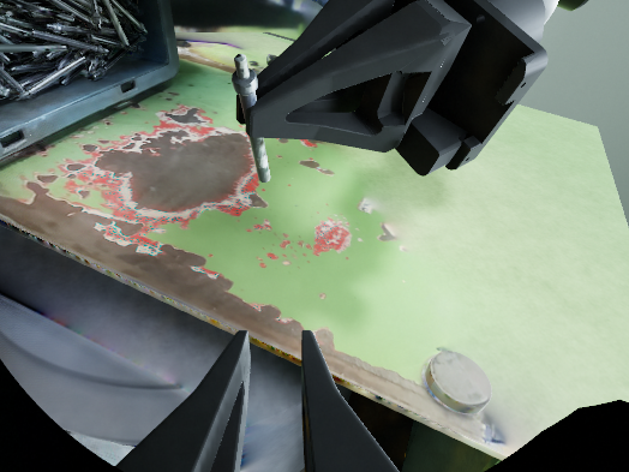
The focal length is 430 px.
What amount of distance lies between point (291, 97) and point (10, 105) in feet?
1.085

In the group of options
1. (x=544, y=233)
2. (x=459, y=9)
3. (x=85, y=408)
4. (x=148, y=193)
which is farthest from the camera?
(x=544, y=233)

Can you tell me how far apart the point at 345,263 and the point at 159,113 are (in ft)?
0.885

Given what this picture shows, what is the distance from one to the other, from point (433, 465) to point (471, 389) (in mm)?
156

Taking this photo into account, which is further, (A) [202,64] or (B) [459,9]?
(A) [202,64]

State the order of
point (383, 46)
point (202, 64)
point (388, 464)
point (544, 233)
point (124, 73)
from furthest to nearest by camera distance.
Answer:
point (202, 64)
point (124, 73)
point (544, 233)
point (383, 46)
point (388, 464)

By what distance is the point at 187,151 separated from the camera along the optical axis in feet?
1.292

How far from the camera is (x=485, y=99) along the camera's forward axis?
0.612 ft

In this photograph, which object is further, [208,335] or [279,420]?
[208,335]

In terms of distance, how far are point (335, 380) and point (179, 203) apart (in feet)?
0.600

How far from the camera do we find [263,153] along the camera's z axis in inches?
7.39

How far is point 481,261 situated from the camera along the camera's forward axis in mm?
338

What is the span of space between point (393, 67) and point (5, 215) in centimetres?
28.1

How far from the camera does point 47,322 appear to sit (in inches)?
13.29

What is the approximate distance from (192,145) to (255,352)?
19.9 cm

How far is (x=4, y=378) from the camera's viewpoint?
0.56 inches

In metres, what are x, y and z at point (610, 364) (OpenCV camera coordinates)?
(0.187, 0.081, 0.278)

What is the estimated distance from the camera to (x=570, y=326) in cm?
29.9

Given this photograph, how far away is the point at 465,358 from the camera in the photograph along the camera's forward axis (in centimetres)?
25.2

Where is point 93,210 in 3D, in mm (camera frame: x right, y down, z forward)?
(-162, -19, 311)

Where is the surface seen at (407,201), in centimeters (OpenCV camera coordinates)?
(8.3, -3.1, 38.8)

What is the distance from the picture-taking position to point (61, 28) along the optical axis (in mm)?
370

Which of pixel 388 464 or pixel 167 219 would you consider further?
pixel 167 219
